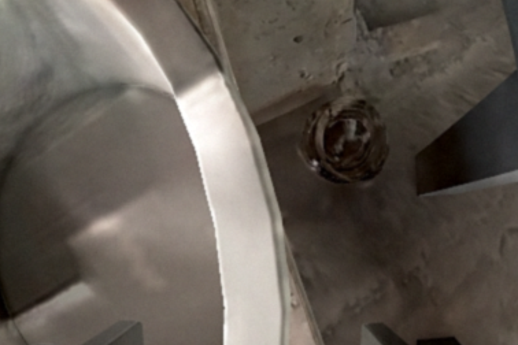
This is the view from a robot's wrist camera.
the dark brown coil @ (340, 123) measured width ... 24.5 centimetres
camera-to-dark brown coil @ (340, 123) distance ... 113.9 centimetres
